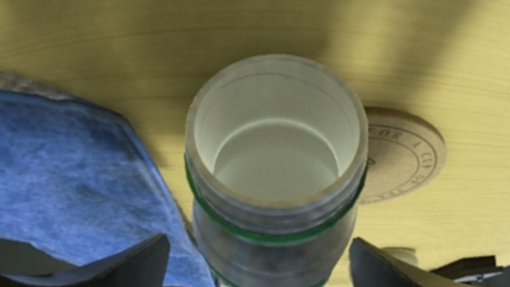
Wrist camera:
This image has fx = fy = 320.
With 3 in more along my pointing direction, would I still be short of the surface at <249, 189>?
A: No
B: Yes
A
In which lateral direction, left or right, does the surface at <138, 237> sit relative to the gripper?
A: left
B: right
A
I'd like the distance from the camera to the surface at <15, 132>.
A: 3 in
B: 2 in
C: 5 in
C
